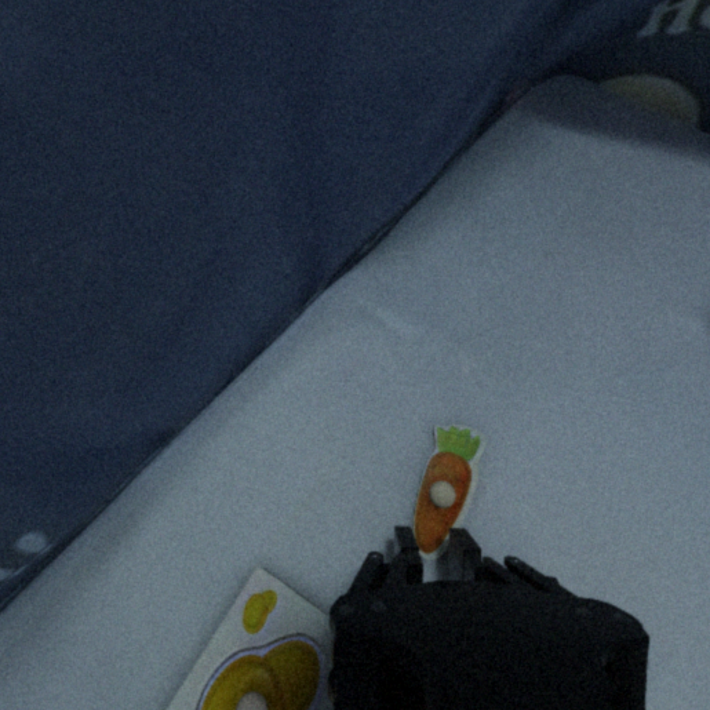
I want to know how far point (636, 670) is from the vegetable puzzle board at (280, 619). 0.138 meters.
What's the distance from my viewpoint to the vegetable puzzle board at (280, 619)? 0.180 meters.
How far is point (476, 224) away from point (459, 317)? 0.081 meters.
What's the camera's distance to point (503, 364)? 0.248 meters.
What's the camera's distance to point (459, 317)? 0.261 meters.
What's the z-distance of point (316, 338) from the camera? 0.250 meters.
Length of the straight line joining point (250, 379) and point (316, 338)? 0.048 meters.
